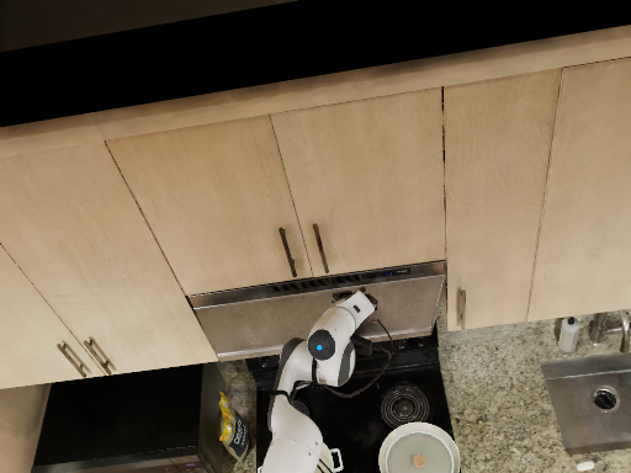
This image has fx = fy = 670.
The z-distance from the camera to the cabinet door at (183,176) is 1.62 m.
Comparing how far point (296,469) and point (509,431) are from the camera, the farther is point (509,431).
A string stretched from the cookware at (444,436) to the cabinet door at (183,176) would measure 1.46 m.
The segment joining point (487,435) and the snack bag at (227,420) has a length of 0.99 m.
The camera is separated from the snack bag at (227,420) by 2.48 m.
